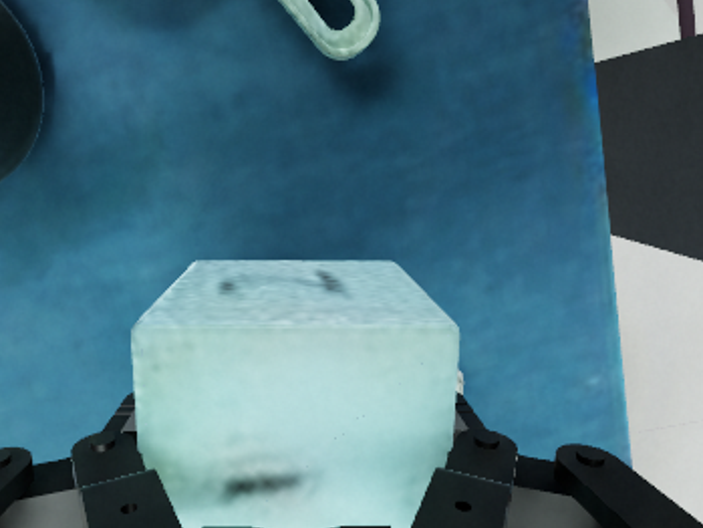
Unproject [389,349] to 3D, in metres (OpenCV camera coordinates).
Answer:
(0.007, 0.018, 0.110)

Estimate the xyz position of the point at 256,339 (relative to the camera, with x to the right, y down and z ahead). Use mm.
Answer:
(-21, 16, 107)

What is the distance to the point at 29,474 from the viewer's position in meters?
0.094

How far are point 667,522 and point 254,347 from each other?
76mm

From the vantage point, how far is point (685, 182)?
376 mm

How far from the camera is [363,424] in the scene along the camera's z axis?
0.113m

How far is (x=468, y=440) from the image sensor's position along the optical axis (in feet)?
0.368

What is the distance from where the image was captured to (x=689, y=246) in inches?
15.03

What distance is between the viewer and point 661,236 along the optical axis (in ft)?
1.340

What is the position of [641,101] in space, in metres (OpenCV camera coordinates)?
(0.201, -0.115, 0.406)

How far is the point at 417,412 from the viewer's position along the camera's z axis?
0.114 metres

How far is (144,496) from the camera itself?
79 millimetres

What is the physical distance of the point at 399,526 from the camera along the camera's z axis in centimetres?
11.9
